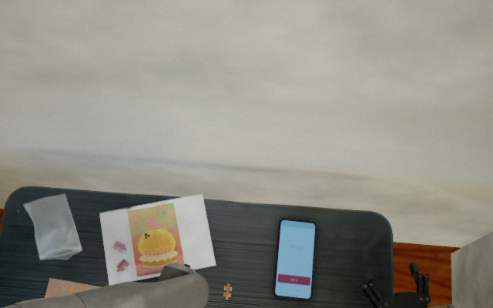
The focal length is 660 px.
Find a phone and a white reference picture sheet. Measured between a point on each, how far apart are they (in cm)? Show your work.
Phone: at (286, 278), depth ≈ 131.0 cm
White reference picture sheet: at (156, 246), depth ≈ 132.3 cm
Gap in the image plane ≈ 26.9 cm
Depth gap = 132.3 - 131.0 = 1.3 cm
Straight-line distance = sqrt(gap in the image plane^2 + depth gap^2) = sqrt(26.9^2 + 1.3^2) = 26.9 cm
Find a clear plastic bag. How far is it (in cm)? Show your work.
Location: (58, 232)
Edges: (43, 197), (62, 259)
Span in the image = sqrt((62 - 43)^2 + (259 - 197)^2) = 65 px
Real span ≈ 13.5 cm
Distance = focal length * real span / span in the image = 660 * 13.5 / 65 = 137.1 cm
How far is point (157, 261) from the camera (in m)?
1.31
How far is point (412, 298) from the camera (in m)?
1.07
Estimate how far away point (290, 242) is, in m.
1.33
